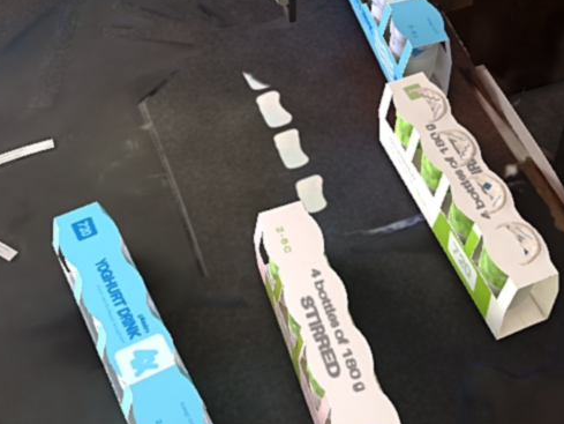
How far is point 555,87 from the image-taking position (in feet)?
6.893

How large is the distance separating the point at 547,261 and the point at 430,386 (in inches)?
6.45

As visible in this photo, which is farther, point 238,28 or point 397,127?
point 238,28

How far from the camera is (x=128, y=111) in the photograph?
1.115 meters

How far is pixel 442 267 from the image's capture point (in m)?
0.972

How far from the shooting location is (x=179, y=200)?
104.0 centimetres

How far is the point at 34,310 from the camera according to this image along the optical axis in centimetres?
97.6

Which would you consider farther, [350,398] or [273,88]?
[273,88]

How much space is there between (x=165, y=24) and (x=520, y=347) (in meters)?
0.600

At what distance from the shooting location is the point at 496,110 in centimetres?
108.3

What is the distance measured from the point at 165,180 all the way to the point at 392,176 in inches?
10.03

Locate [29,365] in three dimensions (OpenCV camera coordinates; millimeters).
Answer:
(-247, 150, 942)

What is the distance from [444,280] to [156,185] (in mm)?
336

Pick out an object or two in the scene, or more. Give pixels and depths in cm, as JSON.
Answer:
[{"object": "blue yoghurt pack", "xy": [136, 373], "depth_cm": 81.8}]

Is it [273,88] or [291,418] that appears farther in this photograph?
[273,88]

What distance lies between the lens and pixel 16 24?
3.962ft

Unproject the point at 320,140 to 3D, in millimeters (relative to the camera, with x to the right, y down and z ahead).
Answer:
(44, -83, 1074)

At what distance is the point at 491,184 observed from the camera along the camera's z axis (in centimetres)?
90.5
